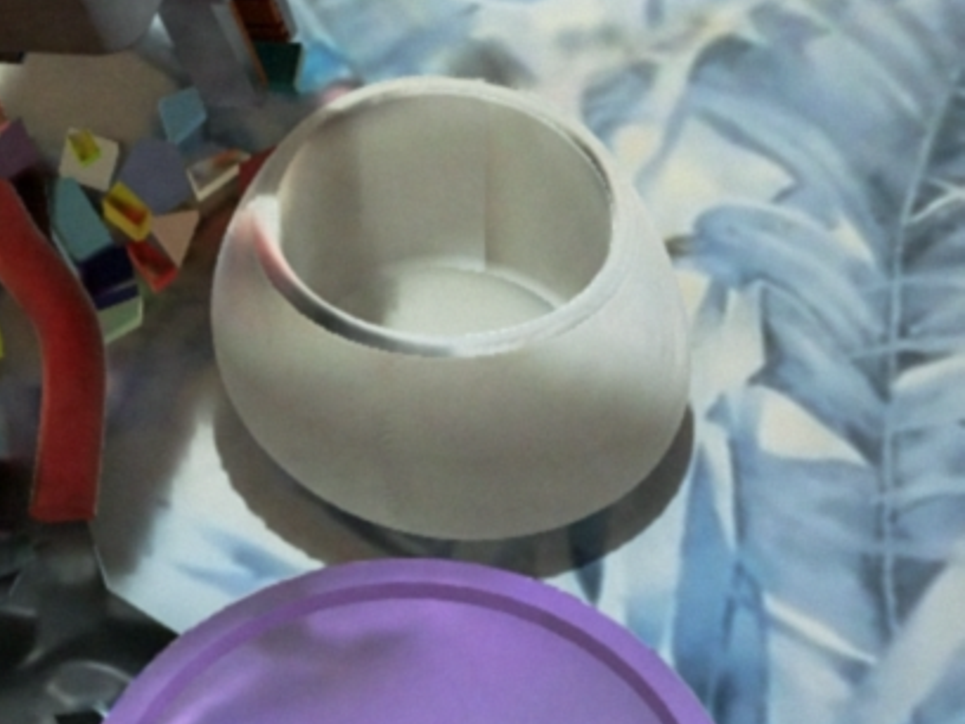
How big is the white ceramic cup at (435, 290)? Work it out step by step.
True span: about 11.6 cm
Endpoints: (359, 87), (526, 534)
Apparent span = sqrt((526 - 359)^2 + (534 - 87)^2) = 477 px
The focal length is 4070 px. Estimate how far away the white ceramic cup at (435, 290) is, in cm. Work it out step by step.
Distance from the camera = focal length * true span / apparent span = 4070 * 11.6 / 477 = 99.0 cm
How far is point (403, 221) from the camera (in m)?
1.03
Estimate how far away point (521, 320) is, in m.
1.03
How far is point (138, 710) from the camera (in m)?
0.91
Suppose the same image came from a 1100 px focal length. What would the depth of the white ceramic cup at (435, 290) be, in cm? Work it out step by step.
Distance from the camera = focal length * true span / apparent span = 1100 * 11.6 / 477 = 26.8 cm
